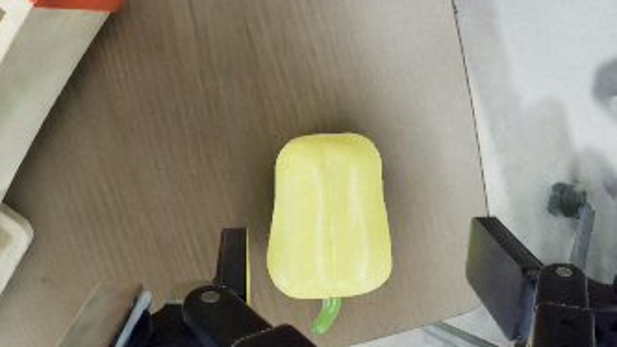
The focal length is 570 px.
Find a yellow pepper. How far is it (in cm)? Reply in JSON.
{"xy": [317, 206], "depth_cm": 19.0}
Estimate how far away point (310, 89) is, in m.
0.22
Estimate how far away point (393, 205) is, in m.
0.23
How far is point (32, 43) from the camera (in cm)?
13.4
